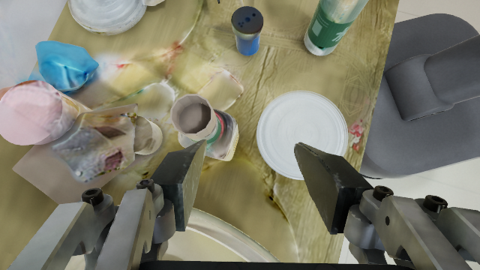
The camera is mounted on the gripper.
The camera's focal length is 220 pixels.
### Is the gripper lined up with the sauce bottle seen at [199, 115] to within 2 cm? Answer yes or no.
no

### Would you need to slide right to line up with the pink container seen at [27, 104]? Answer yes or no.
no

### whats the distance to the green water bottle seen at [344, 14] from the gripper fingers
25.9 cm

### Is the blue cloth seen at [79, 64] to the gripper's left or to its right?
left

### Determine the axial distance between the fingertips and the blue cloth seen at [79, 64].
25.5 cm

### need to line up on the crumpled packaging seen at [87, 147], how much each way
21.4 cm to the left, then 6.7 cm down

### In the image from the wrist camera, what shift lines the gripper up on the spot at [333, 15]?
11.9 cm to the right, then 10.2 cm up

